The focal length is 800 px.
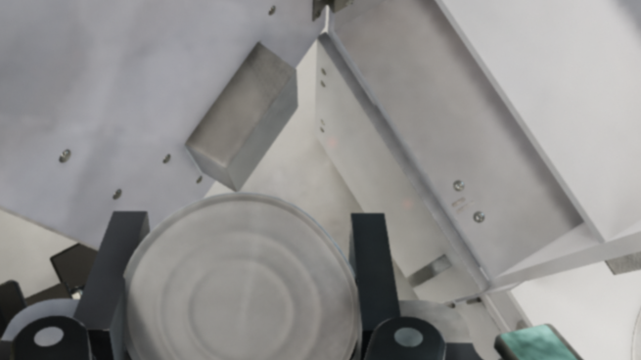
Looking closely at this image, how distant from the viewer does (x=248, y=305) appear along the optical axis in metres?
0.145

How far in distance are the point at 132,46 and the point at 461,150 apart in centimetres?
35.5

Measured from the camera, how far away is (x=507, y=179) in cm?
63.5

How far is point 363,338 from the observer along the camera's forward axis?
0.134 meters

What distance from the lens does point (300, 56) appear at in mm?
655

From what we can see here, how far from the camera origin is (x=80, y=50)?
304mm

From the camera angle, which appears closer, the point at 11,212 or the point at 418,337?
the point at 418,337

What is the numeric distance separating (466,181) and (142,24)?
0.357m

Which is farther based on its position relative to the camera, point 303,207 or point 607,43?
point 303,207

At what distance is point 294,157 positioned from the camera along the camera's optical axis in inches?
40.01

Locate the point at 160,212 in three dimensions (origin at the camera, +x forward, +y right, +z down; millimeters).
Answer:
(547, -111, 23)

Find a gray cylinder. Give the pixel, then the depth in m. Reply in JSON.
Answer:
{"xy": [201, 335], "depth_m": 0.144}

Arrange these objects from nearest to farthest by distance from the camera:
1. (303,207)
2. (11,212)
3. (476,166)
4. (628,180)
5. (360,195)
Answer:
(11,212), (628,180), (476,166), (360,195), (303,207)

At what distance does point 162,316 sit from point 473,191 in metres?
0.511

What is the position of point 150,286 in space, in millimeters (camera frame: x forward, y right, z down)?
(145, -31, 19)

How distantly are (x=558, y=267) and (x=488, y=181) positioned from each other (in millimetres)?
171

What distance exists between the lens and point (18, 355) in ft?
0.394

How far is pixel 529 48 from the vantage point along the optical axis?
0.410 meters
